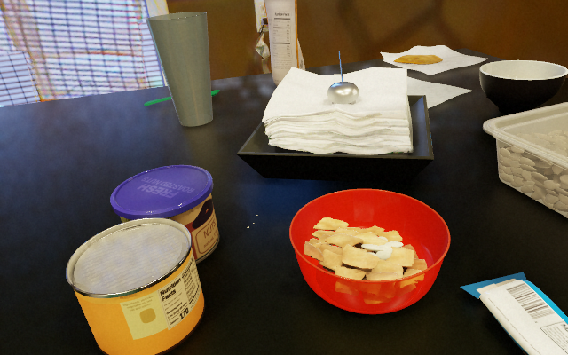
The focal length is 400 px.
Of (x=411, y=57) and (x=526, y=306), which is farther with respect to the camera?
(x=411, y=57)

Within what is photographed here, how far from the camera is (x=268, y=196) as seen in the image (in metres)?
0.46

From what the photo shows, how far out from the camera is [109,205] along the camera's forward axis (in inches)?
18.40

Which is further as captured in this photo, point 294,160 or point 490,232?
point 294,160

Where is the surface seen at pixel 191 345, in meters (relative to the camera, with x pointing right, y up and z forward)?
(-0.065, -0.119, 0.282)

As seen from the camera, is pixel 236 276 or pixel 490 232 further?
pixel 490 232

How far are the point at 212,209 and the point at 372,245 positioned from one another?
0.492 ft

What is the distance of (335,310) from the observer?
0.30m

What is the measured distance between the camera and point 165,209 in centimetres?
32.3

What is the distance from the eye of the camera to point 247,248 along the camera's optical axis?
0.37 meters

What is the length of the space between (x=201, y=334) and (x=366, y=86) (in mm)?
366

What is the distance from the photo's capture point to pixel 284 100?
49.6 cm

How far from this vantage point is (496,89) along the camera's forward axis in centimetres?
58.3

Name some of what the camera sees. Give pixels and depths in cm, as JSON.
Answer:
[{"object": "grey tall cup", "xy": [193, 67], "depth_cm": 62.9}, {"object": "tin can", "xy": [161, 299], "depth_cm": 26.0}, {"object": "bowl", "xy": [517, 79], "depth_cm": 55.5}, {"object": "white blue snack wrapper", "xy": [544, 335], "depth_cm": 24.8}]

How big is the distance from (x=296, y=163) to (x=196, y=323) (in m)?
0.22

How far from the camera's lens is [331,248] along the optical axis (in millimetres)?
295

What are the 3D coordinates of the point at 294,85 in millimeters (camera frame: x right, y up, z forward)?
(14, 123, 536)

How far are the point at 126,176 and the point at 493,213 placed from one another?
1.444 feet
